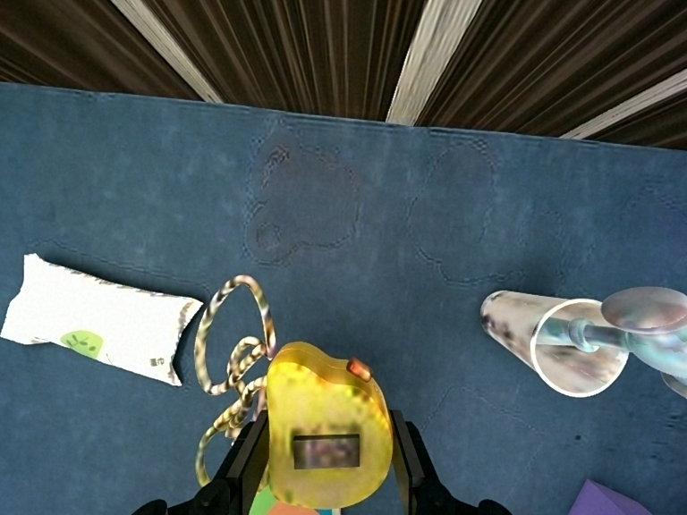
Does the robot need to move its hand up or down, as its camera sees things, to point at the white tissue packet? up
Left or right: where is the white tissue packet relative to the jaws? left
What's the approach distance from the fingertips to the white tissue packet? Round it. 9 cm
